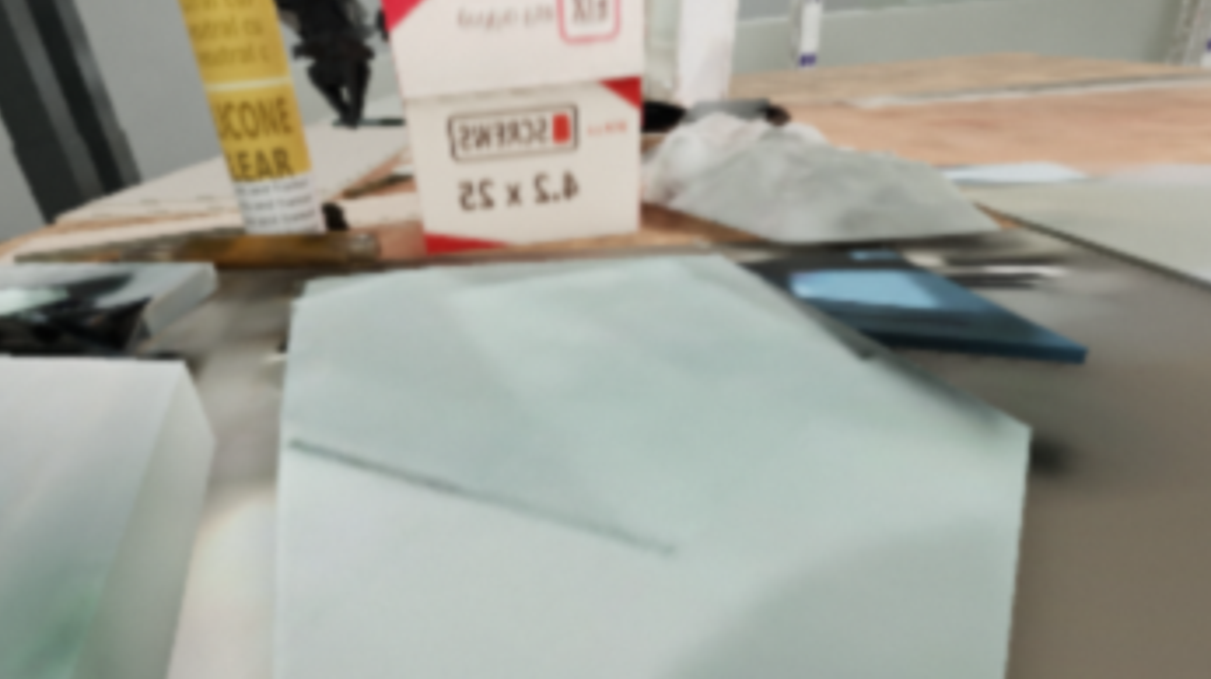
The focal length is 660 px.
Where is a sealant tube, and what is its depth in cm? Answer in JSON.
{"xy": [232, 61], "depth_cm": 35.2}
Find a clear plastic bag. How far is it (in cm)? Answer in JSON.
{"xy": [726, 159], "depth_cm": 40.3}
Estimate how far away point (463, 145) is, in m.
0.37
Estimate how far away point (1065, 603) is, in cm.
14.0
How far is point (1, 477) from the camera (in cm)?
15.6
